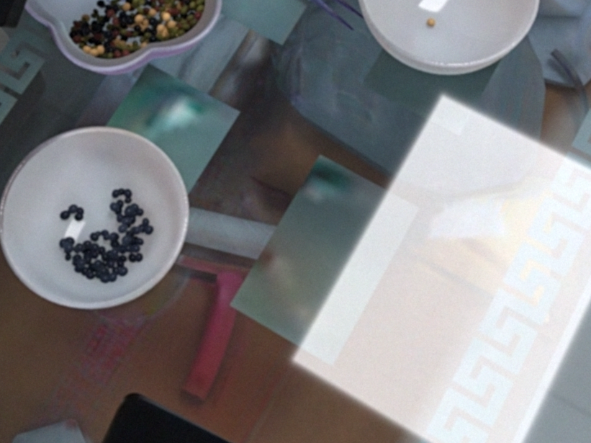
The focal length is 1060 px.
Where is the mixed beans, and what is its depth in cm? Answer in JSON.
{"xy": [112, 43], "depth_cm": 77.2}
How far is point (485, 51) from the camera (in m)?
0.734
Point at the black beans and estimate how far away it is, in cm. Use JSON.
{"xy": [132, 243], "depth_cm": 70.3}
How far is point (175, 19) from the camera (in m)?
0.777
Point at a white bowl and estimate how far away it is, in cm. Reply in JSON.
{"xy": [474, 11], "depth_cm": 75.9}
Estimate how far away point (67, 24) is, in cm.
78.9
